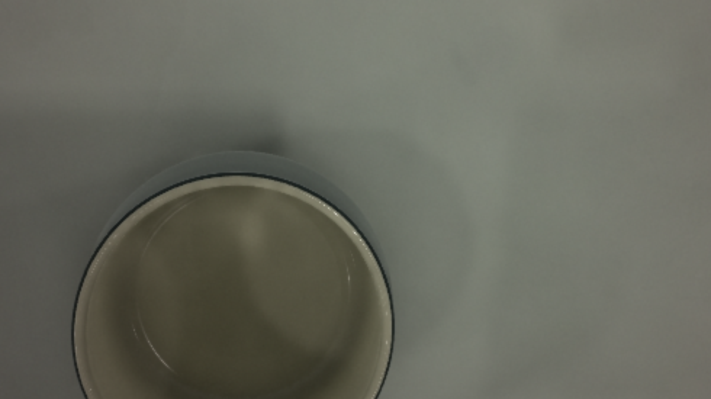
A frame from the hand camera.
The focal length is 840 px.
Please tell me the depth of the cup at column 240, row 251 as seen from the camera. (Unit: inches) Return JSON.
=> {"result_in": 12}
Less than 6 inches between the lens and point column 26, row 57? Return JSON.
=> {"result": false}
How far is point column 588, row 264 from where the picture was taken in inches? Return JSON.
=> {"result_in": 12}
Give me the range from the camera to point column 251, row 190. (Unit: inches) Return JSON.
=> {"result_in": 12}
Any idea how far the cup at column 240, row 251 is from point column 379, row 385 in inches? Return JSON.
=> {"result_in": 4}
